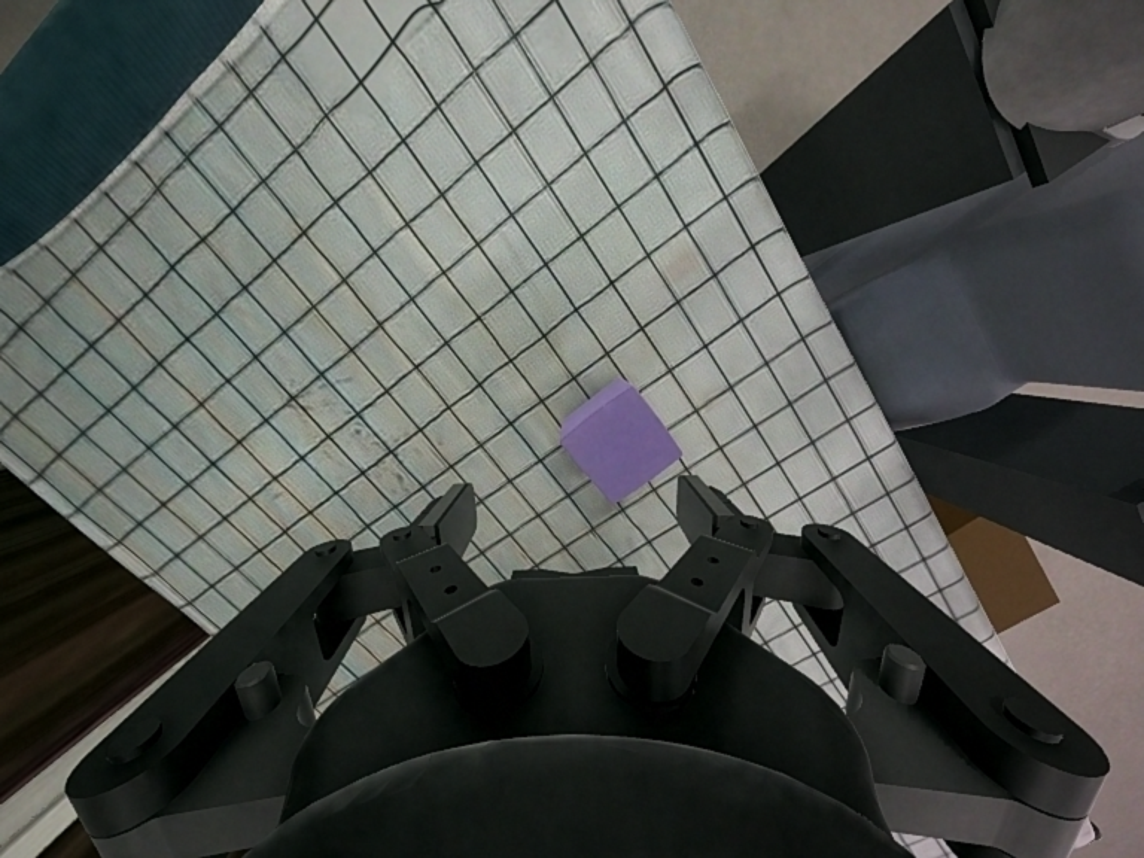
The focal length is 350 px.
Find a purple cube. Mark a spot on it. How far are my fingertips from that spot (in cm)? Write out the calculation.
Where the fingertips would meet: pixel (575, 496), depth ~ 15.2 cm
Purple cube: pixel (617, 434), depth ~ 26.2 cm
Forward = object depth - fingertip depth = 26.2 - 15.2 = 11.0 cm
Right of the fingertips ~ 3.3 cm
Down from the fingertips ~ -2.5 cm
Straight-line distance = sqrt(forward**2 + right**2 + down**2) = sqrt(11.0**2 + 3.3**2 + (-2.5)**2) = 11.8 cm
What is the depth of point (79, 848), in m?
0.29
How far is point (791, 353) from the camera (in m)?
0.31
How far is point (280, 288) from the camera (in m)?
0.30
